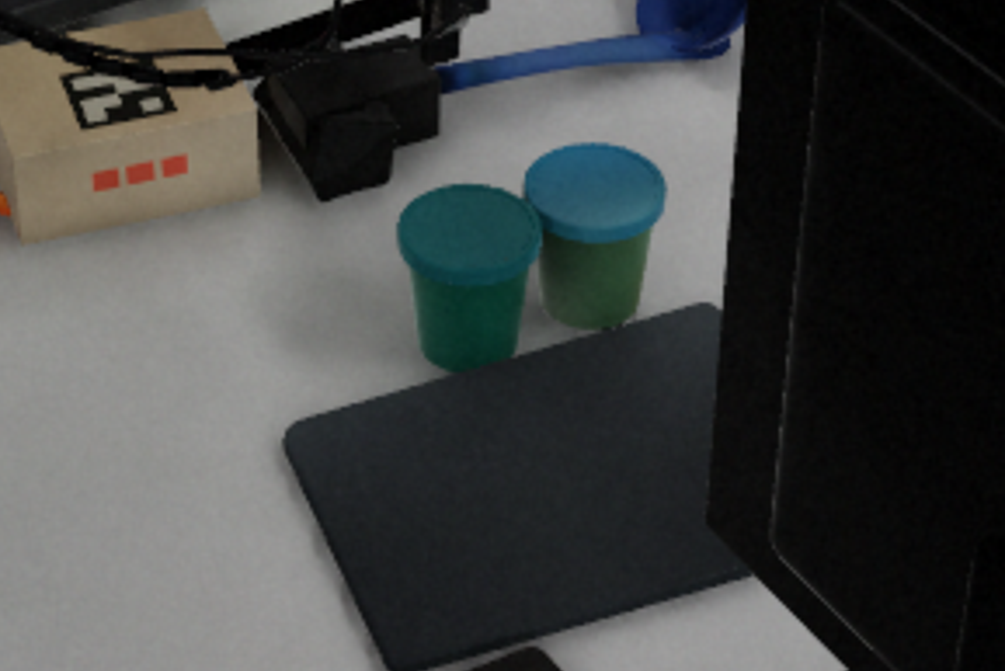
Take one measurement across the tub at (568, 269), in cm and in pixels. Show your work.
Real size ≈ 5.3 cm
Edges: (539, 280), (642, 277)
Size in pixels = √((642 − 539)² + (280 − 277)²) = 103 px
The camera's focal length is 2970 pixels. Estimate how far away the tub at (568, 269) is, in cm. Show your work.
Depth = focal length × real size ÷ size in pixels = 2970 × 5.3 ÷ 103 = 152.8 cm
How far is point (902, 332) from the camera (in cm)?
87.4
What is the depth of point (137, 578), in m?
1.408
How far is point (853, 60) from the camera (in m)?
0.851
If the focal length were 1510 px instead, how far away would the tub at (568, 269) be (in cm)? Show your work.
Depth = focal length × real size ÷ size in pixels = 1510 × 5.3 ÷ 103 = 77.7 cm
